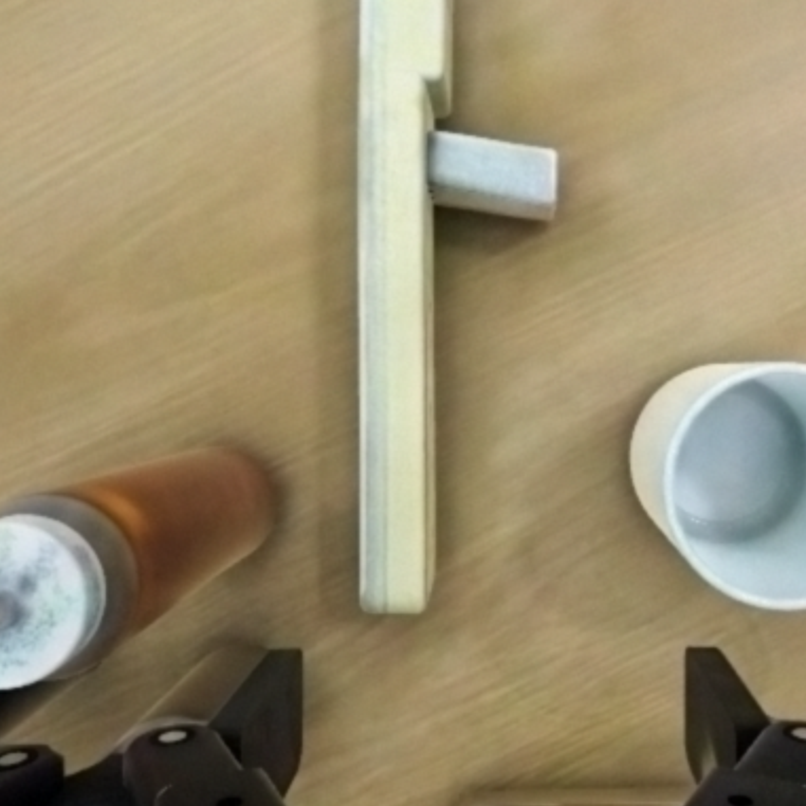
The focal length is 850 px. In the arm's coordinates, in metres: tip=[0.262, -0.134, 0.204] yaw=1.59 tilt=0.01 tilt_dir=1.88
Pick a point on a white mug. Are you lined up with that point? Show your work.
White mug: at (785, 483)
Where the gripper would land: (497, 518)
Gap right in the image ≈ 0.118 m
Gap up in the image ≈ 0.015 m
Image right, in the arm's axes = (cos(yaw), sin(yaw)) = (cos(1.59), sin(1.59)) = (-0.019, 1.000)
Image up, in the arm's axes = (-sin(yaw), cos(yaw)) = (-1.000, -0.019)
Move = gap right · image right + gap up · image up = 0.118 · (-0.019, 1.000) + 0.015 · (-1.000, -0.019) = (-0.017, 0.118) m
New position = tip + move = (0.262, -0.134) + (-0.017, 0.118) = (0.245, -0.016) m
Distance to move = √((-0.017)² + 0.118²) = 0.119 m
Lined up (within 0.02 m)? 0.119 ≥ 0.02, so no
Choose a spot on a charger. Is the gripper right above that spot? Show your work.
Charger: at (519, 168)
Where the gripper would land: (497, 518)
Gap right in the image ≈ 0.008 m
Gap up in the image ≈ 0.136 m
Image right, in the arm's axes = (cos(yaw), sin(yaw)) = (cos(1.59), sin(1.59)) = (-0.019, 1.000)
Image up, in the arm's axes = (-sin(yaw), cos(yaw)) = (-1.000, -0.019)
Move = gap right · image right + gap up · image up = 0.008 · (-0.019, 1.000) + 0.136 · (-1.000, -0.019) = (-0.136, 0.005) m
New position = tip + move = (0.262, -0.134) + (-0.136, 0.005) = (0.126, -0.129) m
Distance to move = √((-0.136)² + 0.005²) = 0.136 m
Lined up (within 0.02 m)? 0.136 ≥ 0.02, so no
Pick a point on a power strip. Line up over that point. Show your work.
Power strip: at (390, 422)
Where the gripper would land: (497, 518)
Gap right in the image ≈ -0.038 m
Gap up in the image ≈ 0.043 m
Image right, in the arm's axes = (cos(yaw), sin(yaw)) = (cos(1.59), sin(1.59)) = (-0.019, 1.000)
Image up, in the arm's axes = (-sin(yaw), cos(yaw)) = (-1.000, -0.019)
Move = gap right · image right + gap up · image up = -0.038 · (-0.019, 1.000) + 0.043 · (-1.000, -0.019) = (-0.042, -0.039) m
New position = tip + move = (0.262, -0.134) + (-0.042, -0.039) = (0.220, -0.173) m
Distance to move = √((-0.042)² + (-0.039)²) = 0.057 m
Lined up before the move (within 0.02 m)? 0.057 ≥ 0.02, so no
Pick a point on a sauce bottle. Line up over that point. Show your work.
Sauce bottle: at (132, 529)
Where the gripper would land: (497, 518)
Gap right in the image ≈ -0.097 m
Gap up in the image ≈ 0.020 m
Image right, in the arm's axes = (cos(yaw), sin(yaw)) = (cos(1.59), sin(1.59)) = (-0.019, 1.000)
Image up, in the arm's axes = (-sin(yaw), cos(yaw)) = (-1.000, -0.019)
Move = gap right · image right + gap up · image up = -0.097 · (-0.019, 1.000) + 0.020 · (-1.000, -0.019) = (-0.018, -0.097) m
New position = tip + move = (0.262, -0.134) + (-0.018, -0.097) = (0.244, -0.231) m
Distance to move = √((-0.018)² + (-0.097)²) = 0.099 m
Lined up before the move (within 0.02 m)? 0.099 ≥ 0.02, so no
